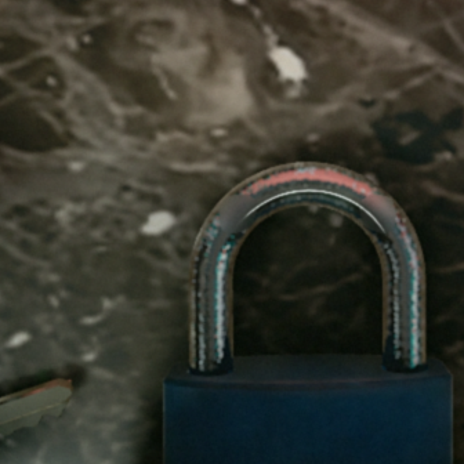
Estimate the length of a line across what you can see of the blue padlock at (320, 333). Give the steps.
Physical size ≈ 3.1 cm
Edges: (189, 333), (425, 333)
Size in the image = 425 − 189 = 236 px
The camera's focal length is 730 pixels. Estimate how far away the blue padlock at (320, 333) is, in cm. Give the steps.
Distance = focal length × physical size / size in the image = 730 × 3.1 / 236 = 9.6 cm
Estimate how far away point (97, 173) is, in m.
0.103
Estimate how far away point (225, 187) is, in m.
0.104
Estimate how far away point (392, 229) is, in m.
0.095
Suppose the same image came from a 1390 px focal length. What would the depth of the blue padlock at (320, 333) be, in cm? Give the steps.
Distance = focal length × physical size / size in the image = 1390 × 3.1 / 236 = 18.3 cm
